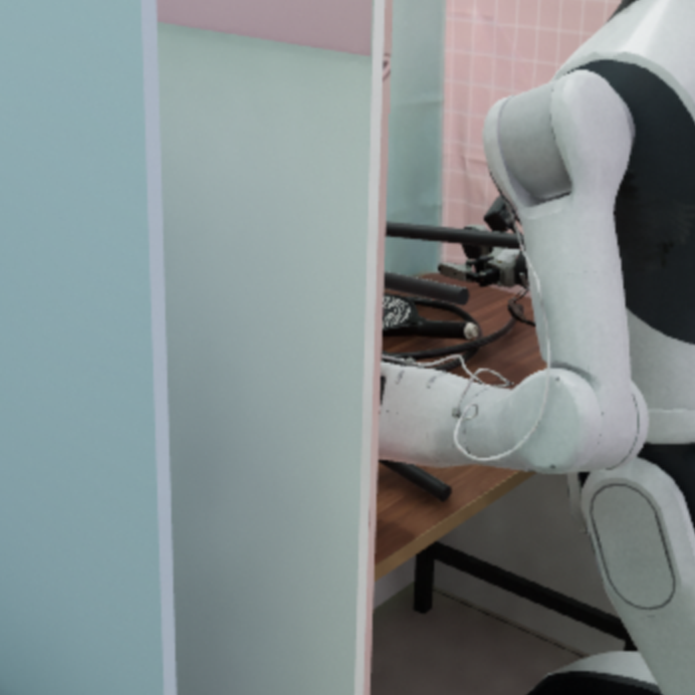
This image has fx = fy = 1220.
Tell me the distance between the camera and the stool at (397, 231). In metres, please. Number only.
=> 1.77
How far would I have to move to get from the stool at (397, 231) to the spot at (648, 239) in a straight line in metres? Number only.
=> 0.53
Quick one: depth of the spot at (363, 237) in metres? Number only.
=> 1.15
How much depth separates the spot at (78, 690) from the spot at (638, 347) in metres? Number only.
=> 0.19
Okay, the spot at (403, 351) versus the spot at (335, 686): which one's closer to the camera?
=> spot at (335, 686)
Find the distance between the spot at (658, 339) and the camera. In metres, please. Number only.
=> 1.36
Give me the range from the camera to the spot at (648, 239). In metres, please. Number only.
=> 1.32
